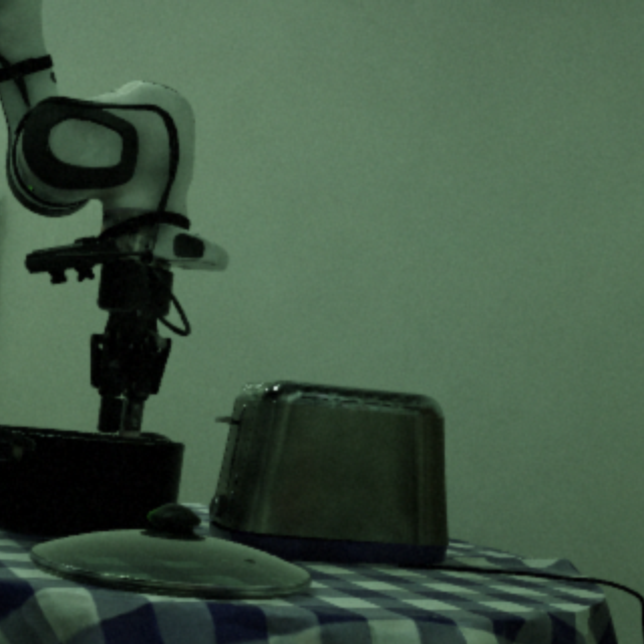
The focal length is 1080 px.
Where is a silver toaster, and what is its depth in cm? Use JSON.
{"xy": [292, 467], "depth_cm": 111.7}
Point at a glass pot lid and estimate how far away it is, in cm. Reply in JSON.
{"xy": [196, 558], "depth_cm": 87.7}
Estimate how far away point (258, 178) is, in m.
1.89
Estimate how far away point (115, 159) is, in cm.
104.4
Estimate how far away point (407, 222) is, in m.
1.71
